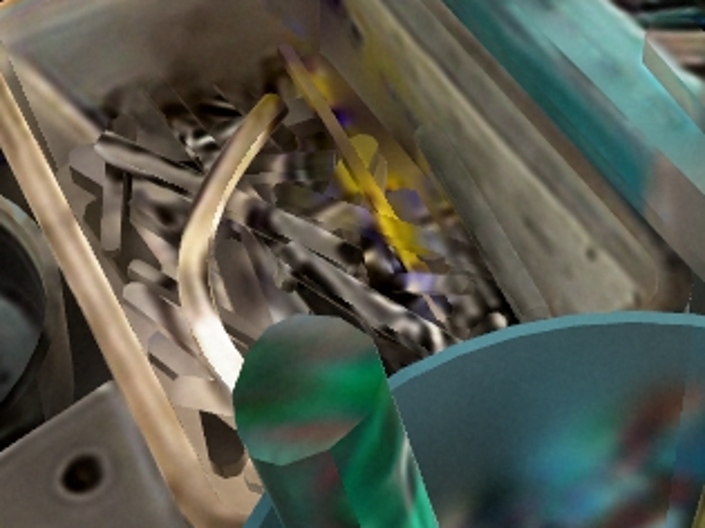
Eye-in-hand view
Query: For this image, determine the depth of the point at 627,68. Report lengths in inches.
Result: The point at 627,68 has a depth from the camera of 17.8 inches.
Query: How far is the point at 650,470 beyond the point at 289,368 as seen from the camera in inches?
Result: The extra depth of the point at 650,470 over the point at 289,368 is 2.4 inches.
Query: Camera distance of the point at 560,307 in inches?
Result: The point at 560,307 sits 15.4 inches from the camera.
Query: How far does the camera sit from the point at 538,253 in inches?
Result: The camera sees the point at 538,253 at a depth of 15.5 inches.
Query: Compute the depth of the point at 471,303 in camera coordinates. Report lengths in inches.
Result: The point at 471,303 appears at a camera distance of 15.1 inches.
